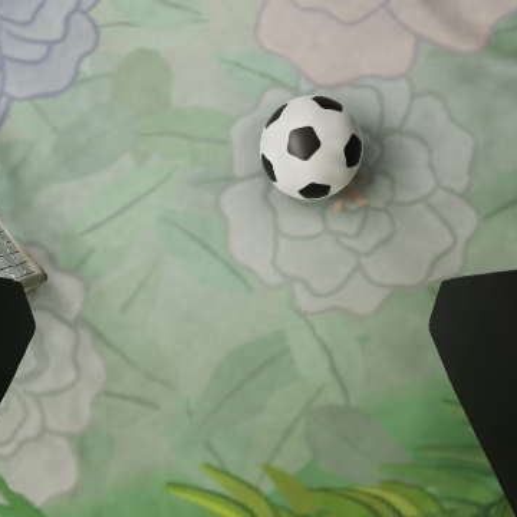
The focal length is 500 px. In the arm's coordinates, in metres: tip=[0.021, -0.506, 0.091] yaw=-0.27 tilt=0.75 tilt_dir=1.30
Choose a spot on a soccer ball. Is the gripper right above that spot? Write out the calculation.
Soccer ball: at (322, 161)
Where the gripper would land: (237, 308)
Offset right in the image: about 0.027 m
Offset up in the image: about 0.046 m
Image right, in the arm's axes = (cos(yaw), sin(yaw)) = (cos(-0.27), sin(-0.27)) = (0.964, -0.267)
Image up, in the arm's axes = (-sin(yaw), cos(yaw)) = (0.267, 0.964)
Move = offset right * image right + offset up * image up = 0.027 * (0.964, -0.267) + 0.046 * (0.267, 0.964) = (0.038, 0.037) m
Target = tip + move = (0.021, -0.506) + (0.038, 0.037) = (0.059, -0.469) m
Distance to move = sqrt(0.038^2 + 0.037^2) = 0.053 m
Lined up (within 0.02 m)? 0.053 >= 0.02, so no
